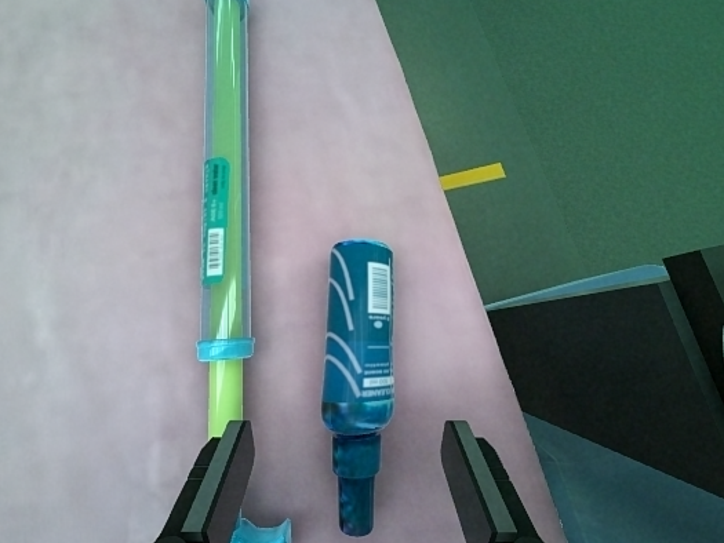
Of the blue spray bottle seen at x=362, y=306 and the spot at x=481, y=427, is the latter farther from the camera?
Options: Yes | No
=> Yes
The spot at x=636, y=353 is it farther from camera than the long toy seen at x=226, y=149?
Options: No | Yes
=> Yes
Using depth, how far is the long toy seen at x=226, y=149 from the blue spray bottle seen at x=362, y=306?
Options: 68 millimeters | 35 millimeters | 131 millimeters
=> 131 millimeters
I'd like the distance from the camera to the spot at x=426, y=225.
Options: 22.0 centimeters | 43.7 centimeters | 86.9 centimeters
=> 22.0 centimeters
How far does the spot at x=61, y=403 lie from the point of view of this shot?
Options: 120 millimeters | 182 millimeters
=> 182 millimeters
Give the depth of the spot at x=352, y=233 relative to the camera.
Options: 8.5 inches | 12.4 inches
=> 8.5 inches
